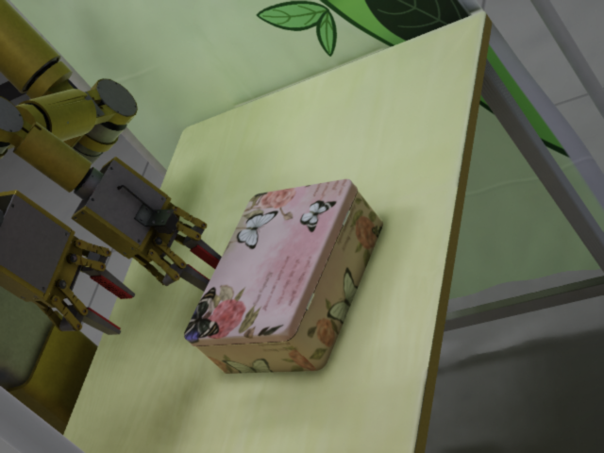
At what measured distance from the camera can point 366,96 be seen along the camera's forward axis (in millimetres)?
1755

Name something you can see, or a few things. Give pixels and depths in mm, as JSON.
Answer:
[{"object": "pink floral butterfly box", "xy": [294, 270], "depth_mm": 1423}]

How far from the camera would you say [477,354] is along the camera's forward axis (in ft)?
7.65

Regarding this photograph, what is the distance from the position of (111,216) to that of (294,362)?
0.30m

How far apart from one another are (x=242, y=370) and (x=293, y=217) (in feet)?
0.68

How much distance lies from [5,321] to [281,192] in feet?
1.49

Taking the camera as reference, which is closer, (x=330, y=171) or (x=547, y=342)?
(x=330, y=171)

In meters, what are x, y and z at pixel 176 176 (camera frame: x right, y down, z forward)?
(-0.209, -0.084, 1.942)

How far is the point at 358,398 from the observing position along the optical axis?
52.54 inches

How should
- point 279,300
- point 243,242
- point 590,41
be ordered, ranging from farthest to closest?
point 590,41 → point 243,242 → point 279,300

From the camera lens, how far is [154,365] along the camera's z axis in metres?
1.62

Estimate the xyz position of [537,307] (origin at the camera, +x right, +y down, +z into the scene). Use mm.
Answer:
(426, 146, 2100)

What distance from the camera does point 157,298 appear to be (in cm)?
172.7

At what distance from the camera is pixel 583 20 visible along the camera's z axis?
2862 mm

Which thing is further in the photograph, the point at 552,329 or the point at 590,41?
the point at 590,41

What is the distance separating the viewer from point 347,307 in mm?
1447

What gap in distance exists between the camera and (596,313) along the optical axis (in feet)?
7.28

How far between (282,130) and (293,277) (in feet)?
1.55
